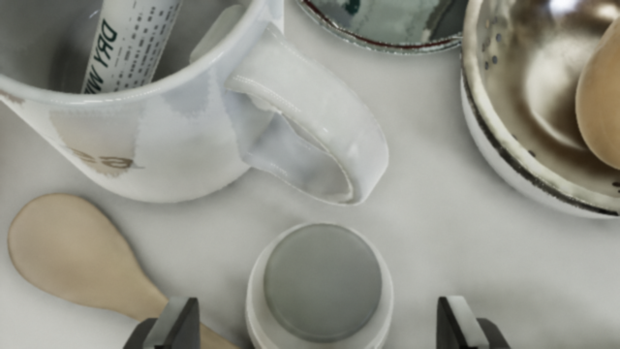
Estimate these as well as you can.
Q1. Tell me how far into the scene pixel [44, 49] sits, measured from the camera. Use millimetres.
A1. ~242 millimetres.

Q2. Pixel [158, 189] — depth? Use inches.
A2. ~9.0 inches.

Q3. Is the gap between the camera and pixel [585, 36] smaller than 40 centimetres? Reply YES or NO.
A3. YES.

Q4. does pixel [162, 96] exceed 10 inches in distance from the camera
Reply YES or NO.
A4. NO.

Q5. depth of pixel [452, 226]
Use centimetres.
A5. ~24.8 centimetres.

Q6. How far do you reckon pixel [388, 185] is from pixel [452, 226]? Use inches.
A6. ~1.0 inches.

